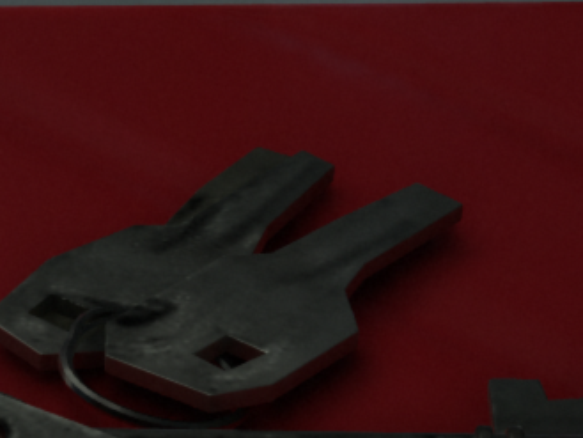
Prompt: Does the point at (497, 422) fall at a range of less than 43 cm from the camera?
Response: Yes.

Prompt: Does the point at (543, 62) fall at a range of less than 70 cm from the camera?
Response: Yes.

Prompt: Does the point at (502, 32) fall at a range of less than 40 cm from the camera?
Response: Yes.

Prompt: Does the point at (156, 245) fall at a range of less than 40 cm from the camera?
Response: Yes.

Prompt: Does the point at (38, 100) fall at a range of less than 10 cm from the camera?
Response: No.

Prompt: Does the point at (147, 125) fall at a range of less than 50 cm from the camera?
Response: Yes.

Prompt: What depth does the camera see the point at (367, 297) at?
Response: About 23 cm.

